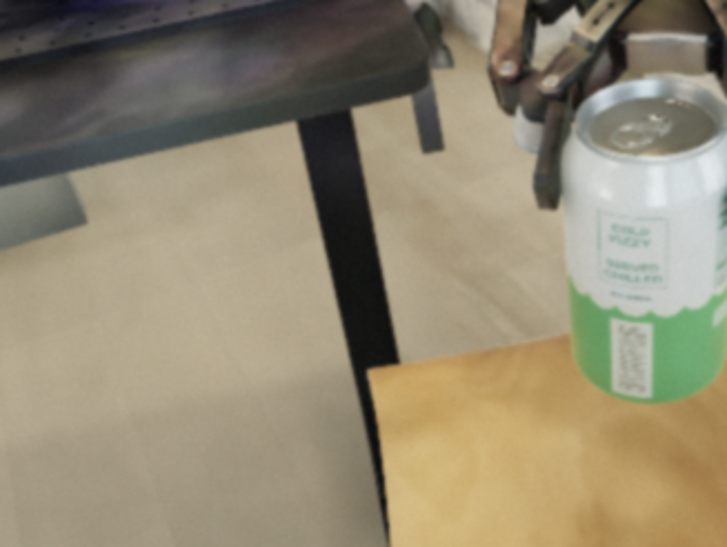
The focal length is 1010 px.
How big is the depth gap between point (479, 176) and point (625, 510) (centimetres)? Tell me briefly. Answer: It's 153.3 cm farther away.
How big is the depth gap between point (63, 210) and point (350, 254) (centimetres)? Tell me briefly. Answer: It's 108.2 cm farther away.
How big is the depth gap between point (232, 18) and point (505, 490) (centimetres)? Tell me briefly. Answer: It's 26.3 cm farther away.
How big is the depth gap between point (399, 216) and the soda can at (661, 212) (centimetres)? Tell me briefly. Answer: It's 160.6 cm farther away.
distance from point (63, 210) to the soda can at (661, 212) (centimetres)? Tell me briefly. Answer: 192.5 cm
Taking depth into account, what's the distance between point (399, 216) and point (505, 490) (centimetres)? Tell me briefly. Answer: It comes to 145.5 cm.
